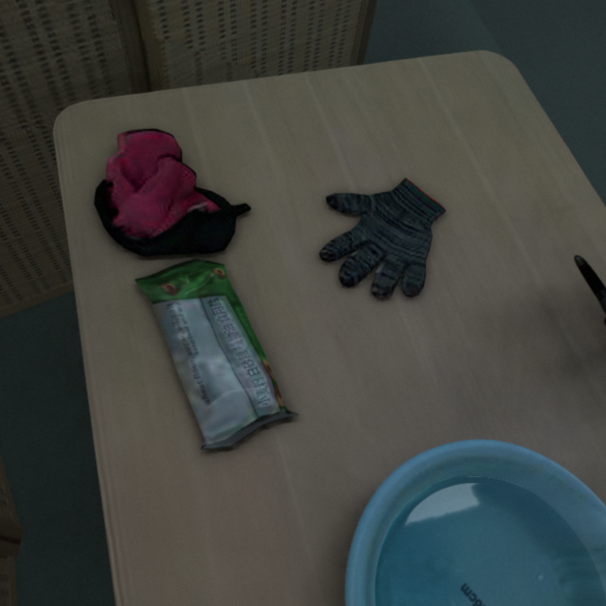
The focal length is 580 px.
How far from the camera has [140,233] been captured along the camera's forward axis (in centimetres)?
66.0

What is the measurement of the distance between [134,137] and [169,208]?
0.378 ft

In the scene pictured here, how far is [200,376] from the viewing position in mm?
588

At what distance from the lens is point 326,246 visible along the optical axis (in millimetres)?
700

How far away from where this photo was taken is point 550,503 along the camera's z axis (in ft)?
1.769

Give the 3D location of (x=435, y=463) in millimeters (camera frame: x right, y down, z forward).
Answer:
(119, 144, 522)

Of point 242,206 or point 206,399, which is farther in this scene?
point 242,206

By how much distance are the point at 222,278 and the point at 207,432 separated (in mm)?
170

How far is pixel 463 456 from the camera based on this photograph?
0.529 meters

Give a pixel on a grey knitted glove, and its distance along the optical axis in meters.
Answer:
(390, 228), 0.720 meters

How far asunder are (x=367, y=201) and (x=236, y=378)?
0.294 meters

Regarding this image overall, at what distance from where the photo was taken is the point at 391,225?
72.3 cm

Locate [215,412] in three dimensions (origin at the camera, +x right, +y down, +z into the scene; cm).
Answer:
(-8.8, 10.8, 57.6)

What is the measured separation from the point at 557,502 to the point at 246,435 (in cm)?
29.8

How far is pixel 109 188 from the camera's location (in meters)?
0.680

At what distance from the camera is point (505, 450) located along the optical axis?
0.532 meters

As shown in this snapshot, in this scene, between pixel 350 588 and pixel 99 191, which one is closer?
pixel 350 588

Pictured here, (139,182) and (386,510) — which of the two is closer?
(386,510)
